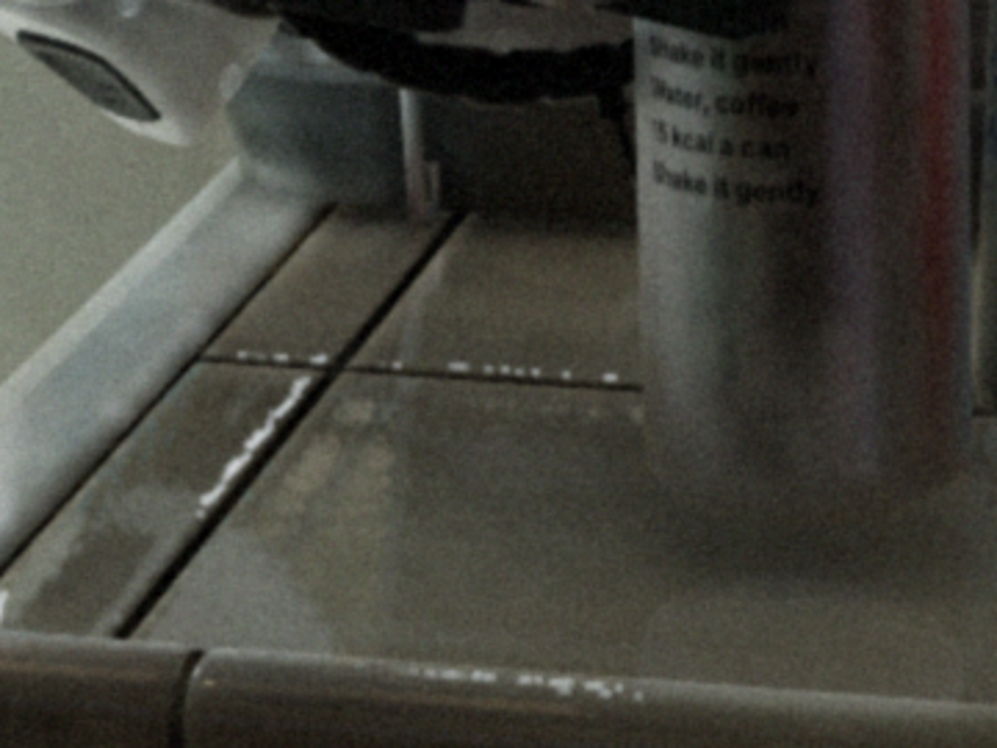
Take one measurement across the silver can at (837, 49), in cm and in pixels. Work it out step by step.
Actual size: about 5.7 cm
Edges: (634, 51), (969, 48)
Size in pixels = sqrt((969 - 634)^2 + (51 - 48)^2) = 335 px
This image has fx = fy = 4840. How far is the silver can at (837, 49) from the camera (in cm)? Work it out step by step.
Depth = focal length * actual size / size in pixels = 4840 * 5.7 / 335 = 82.4 cm
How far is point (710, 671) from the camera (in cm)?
78.9
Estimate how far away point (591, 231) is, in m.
1.046
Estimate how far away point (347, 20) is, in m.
0.837
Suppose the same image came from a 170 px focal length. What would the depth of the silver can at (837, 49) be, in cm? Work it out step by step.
Depth = focal length * actual size / size in pixels = 170 * 5.7 / 335 = 2.9 cm
